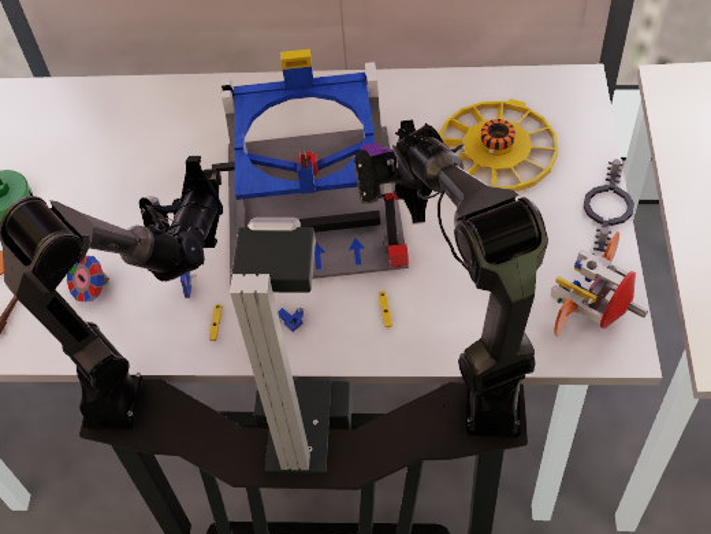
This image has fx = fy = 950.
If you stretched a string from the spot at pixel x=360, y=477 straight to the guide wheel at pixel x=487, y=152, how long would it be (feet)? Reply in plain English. About 2.2ft.
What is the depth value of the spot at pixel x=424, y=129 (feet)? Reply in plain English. The spot at pixel x=424, y=129 sits about 4.4ft away.
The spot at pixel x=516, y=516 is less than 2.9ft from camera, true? No.
